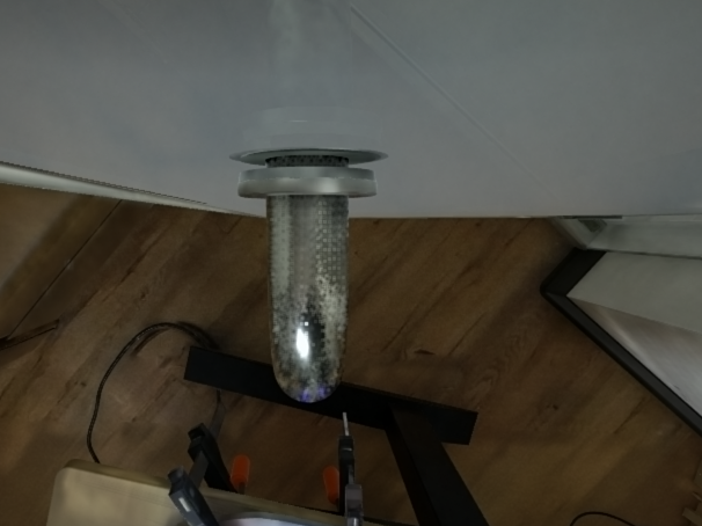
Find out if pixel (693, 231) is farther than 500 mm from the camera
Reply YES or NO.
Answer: YES.
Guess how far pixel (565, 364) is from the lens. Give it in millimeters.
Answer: 1368 mm.
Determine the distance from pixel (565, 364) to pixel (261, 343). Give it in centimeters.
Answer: 74.7 cm.
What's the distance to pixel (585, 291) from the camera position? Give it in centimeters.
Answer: 117.5 cm.
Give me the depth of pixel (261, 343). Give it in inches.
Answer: 50.9 in.
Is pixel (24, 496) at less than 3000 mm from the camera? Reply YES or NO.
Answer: YES.
